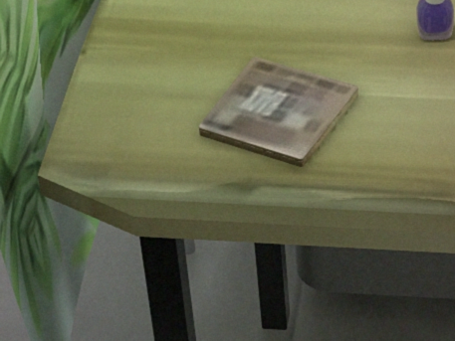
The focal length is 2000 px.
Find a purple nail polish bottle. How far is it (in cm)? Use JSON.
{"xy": [434, 18], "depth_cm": 172.5}
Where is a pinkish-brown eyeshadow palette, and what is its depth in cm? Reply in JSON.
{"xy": [292, 128], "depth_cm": 164.6}
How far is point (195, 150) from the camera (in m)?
1.643
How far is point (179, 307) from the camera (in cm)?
178.1
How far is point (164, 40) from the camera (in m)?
1.753
